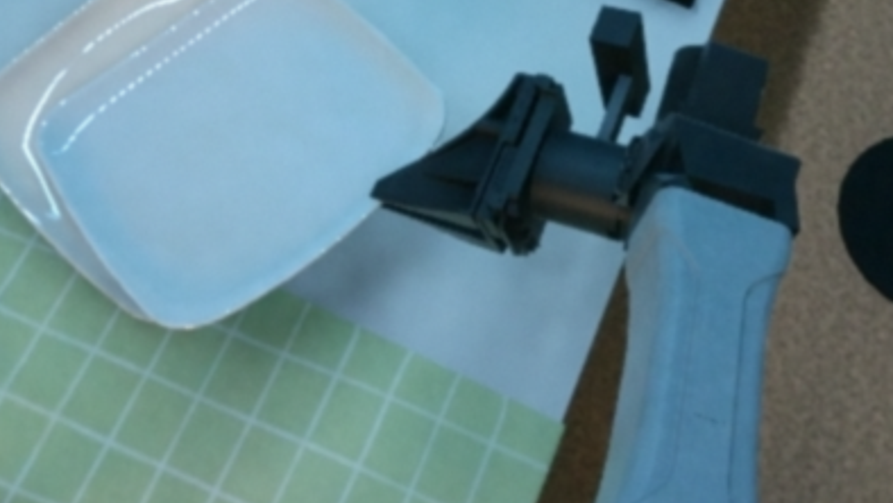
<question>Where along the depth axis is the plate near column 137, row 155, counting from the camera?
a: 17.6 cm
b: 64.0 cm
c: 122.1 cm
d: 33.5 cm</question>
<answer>b</answer>
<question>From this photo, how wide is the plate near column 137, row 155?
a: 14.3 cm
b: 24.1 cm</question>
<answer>b</answer>
